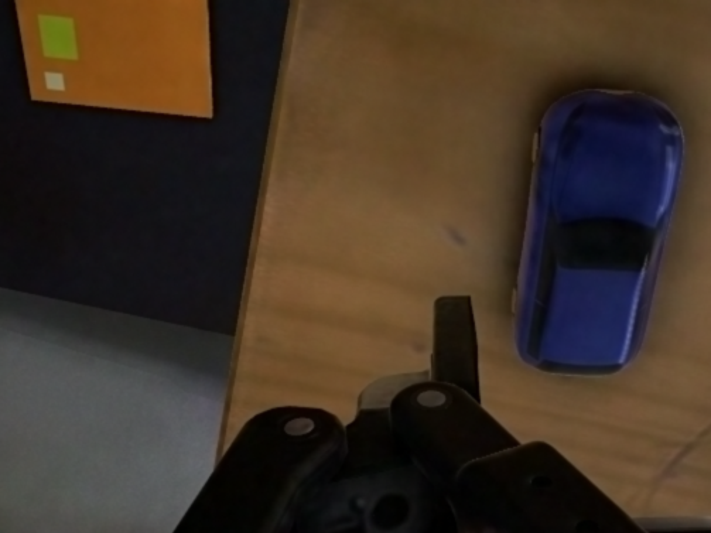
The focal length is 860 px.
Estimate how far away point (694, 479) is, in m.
0.263
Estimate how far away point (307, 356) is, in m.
0.233
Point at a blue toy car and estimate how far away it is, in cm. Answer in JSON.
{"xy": [557, 291], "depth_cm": 19.6}
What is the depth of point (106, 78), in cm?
71.4
